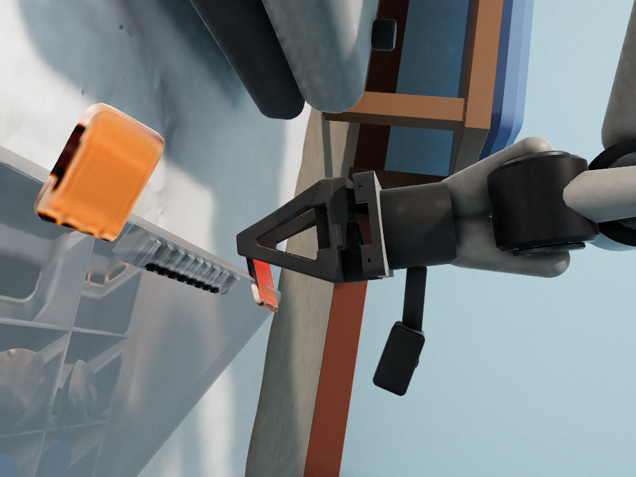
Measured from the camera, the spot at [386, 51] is 1.98 metres away.
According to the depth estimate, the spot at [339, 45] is 0.53 metres from the camera.
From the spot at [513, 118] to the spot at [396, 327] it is 1.01 metres.
